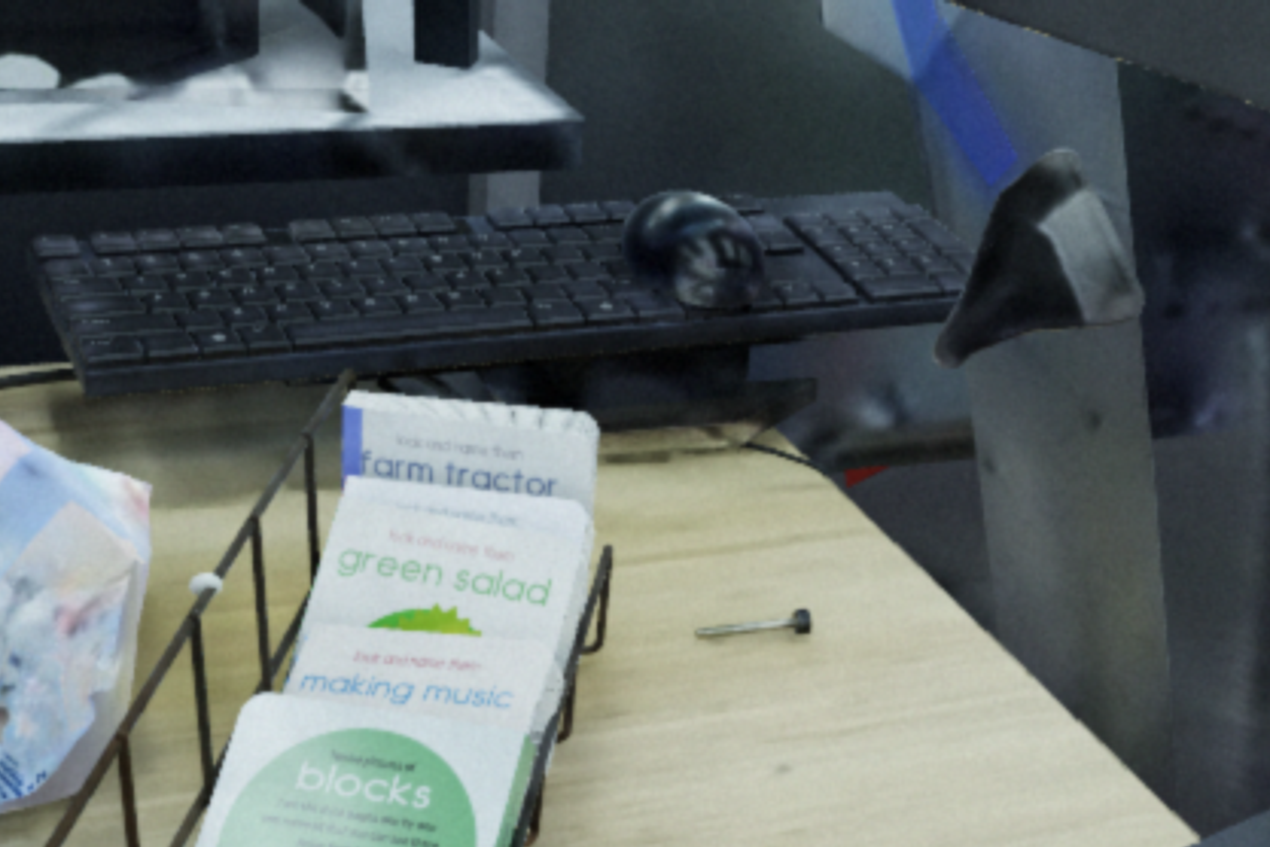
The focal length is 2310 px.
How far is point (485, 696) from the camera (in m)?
0.731
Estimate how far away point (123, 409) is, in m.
1.038
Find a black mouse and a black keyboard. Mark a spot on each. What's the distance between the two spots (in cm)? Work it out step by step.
Black mouse: at (689, 242), depth ≈ 100.8 cm
Black keyboard: at (869, 269), depth ≈ 107.5 cm
Difference across the image ≈ 8.4 cm
Depth difference = 107.5 - 100.8 = 6.7 cm
Straight-line distance = √(difference across the image² + depth difference²) = √(8.4² + 6.7²) = 10.7 cm
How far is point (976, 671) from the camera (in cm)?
89.5
